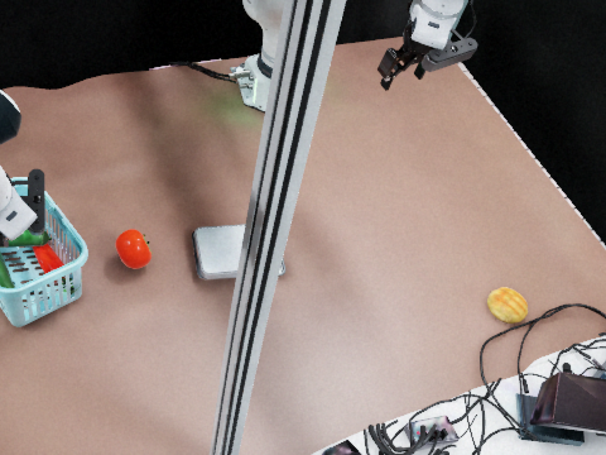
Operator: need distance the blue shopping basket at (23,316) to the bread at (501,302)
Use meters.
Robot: approx. 1.07 m
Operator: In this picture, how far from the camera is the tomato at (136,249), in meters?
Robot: approx. 1.65 m
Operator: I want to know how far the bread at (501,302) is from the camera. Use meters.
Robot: approx. 1.78 m
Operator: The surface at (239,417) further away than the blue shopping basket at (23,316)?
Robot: no
